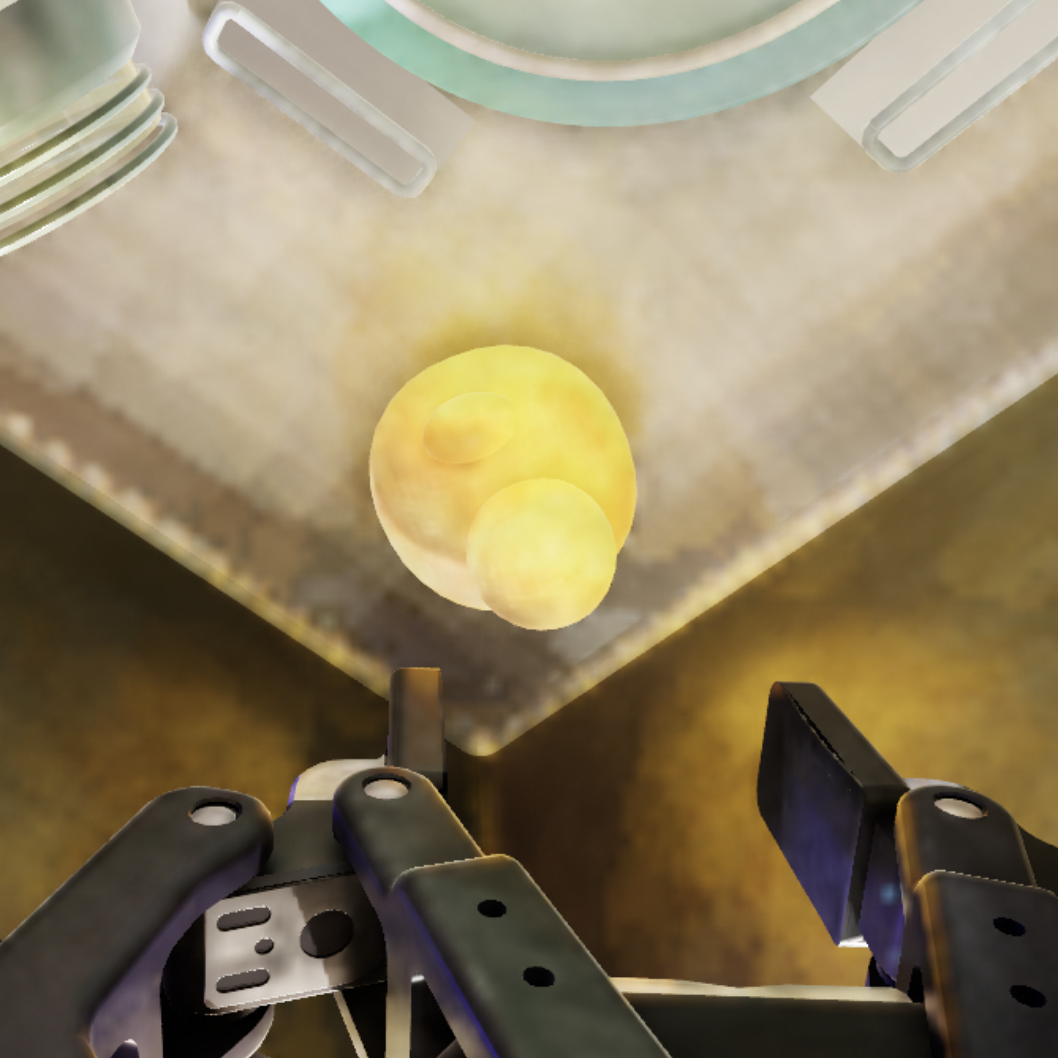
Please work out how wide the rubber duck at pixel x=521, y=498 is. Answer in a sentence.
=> The span of the rubber duck at pixel x=521, y=498 from edge to edge is 6.8 centimetres.
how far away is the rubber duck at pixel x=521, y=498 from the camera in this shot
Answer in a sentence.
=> The depth of the rubber duck at pixel x=521, y=498 is 23.8 centimetres.
